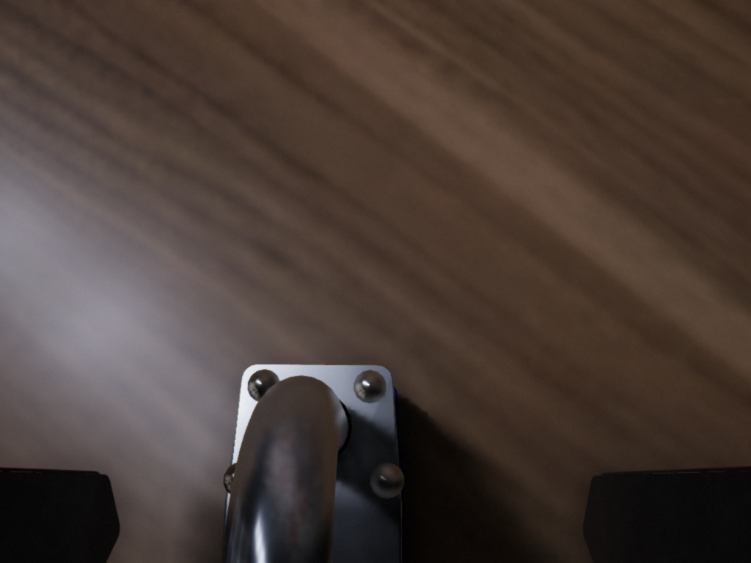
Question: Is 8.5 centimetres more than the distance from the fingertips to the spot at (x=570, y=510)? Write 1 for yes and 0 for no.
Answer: 1

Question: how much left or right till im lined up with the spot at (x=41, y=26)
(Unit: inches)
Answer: 2.9 inches to the left

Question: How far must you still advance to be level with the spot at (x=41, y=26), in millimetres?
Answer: 86 millimetres

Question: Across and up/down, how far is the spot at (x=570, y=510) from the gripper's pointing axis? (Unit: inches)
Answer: 1.6 inches to the right, 0.7 inches down

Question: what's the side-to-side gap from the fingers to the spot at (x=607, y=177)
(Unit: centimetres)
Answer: 5.5 centimetres to the right

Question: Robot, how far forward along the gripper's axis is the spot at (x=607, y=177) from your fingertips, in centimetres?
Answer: 6.2 centimetres

